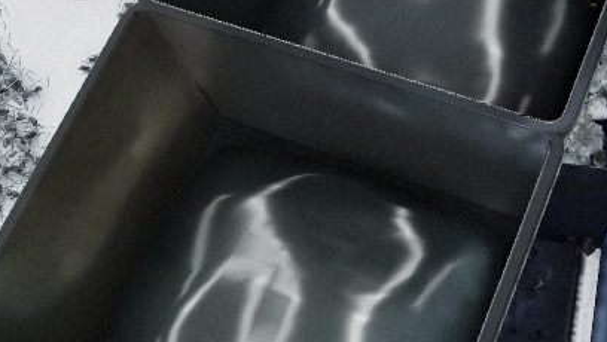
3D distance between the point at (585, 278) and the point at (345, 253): 5 inches.
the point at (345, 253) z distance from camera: 9 inches.
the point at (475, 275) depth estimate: 9 inches.
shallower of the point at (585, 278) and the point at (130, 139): The point at (130, 139).
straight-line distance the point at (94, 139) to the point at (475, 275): 4 inches.
